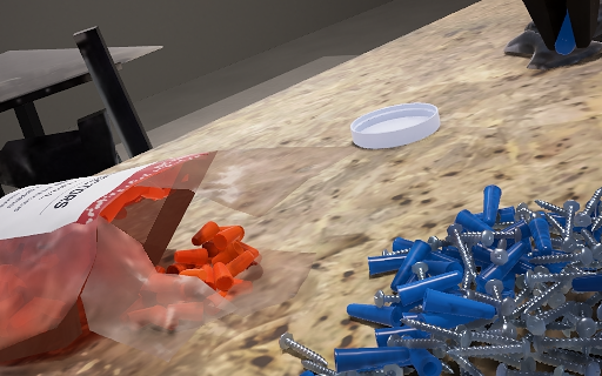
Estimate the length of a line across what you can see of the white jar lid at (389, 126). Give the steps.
Actual size ≈ 6.7 cm
Opposite edges: (351, 134), (439, 117)
Size in the image = sqrt((439 - 351)^2 + (134 - 117)^2) = 90 px
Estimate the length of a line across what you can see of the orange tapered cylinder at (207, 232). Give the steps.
Actual size ≈ 1.7 cm
Opposite edges: (195, 245), (216, 224)
Size in the image = sqrt((216 - 195)^2 + (245 - 224)^2) = 30 px
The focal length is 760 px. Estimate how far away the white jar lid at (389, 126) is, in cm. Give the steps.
Depth = focal length * actual size / size in the image = 760 * 6.7 / 90 = 56.6 cm
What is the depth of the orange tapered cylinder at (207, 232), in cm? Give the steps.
Depth = focal length * actual size / size in the image = 760 * 1.7 / 30 = 43.1 cm
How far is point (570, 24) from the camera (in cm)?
23.9
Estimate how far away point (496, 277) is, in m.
0.33
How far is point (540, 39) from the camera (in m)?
0.69
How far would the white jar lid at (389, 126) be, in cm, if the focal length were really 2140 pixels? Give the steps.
Depth = focal length * actual size / size in the image = 2140 * 6.7 / 90 = 159.3 cm
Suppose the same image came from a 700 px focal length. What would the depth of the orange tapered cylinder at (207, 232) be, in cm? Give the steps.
Depth = focal length * actual size / size in the image = 700 * 1.7 / 30 = 39.7 cm
